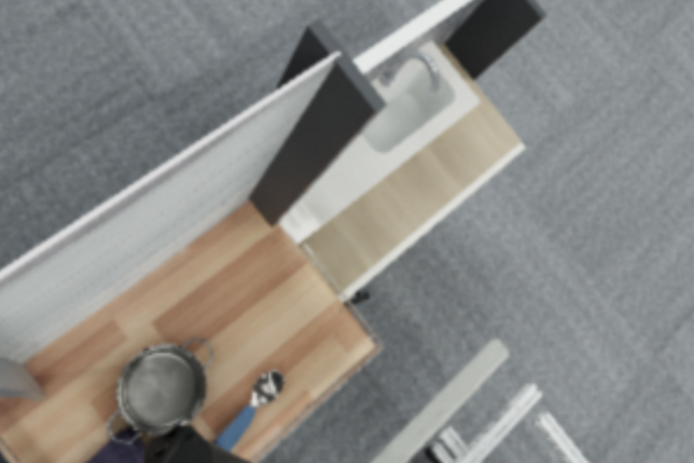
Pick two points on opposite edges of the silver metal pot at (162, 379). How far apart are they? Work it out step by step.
Actual span: about 9.9 cm
Opposite edges: (119, 380), (202, 401)
Span in the image = sqrt((202 - 119)^2 + (401 - 380)^2) = 86 px
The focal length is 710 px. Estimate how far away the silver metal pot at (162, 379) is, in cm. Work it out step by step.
Distance from the camera = focal length * actual span / span in the image = 710 * 9.9 / 86 = 81.7 cm
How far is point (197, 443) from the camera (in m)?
0.573
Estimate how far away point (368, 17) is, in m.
1.771
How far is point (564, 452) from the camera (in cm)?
97.7
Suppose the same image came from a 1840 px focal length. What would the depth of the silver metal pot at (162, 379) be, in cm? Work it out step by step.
Distance from the camera = focal length * actual span / span in the image = 1840 * 9.9 / 86 = 211.8 cm
